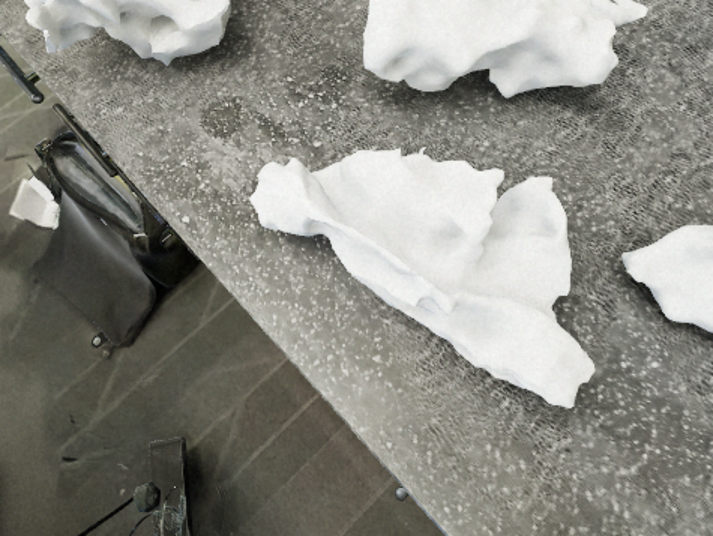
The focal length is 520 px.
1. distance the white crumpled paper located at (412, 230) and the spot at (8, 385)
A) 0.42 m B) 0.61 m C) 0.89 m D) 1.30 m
D
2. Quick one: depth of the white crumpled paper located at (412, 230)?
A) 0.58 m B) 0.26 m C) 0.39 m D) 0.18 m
B
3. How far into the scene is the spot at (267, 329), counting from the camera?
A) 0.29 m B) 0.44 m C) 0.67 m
A
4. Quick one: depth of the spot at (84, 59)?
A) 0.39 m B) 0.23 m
A
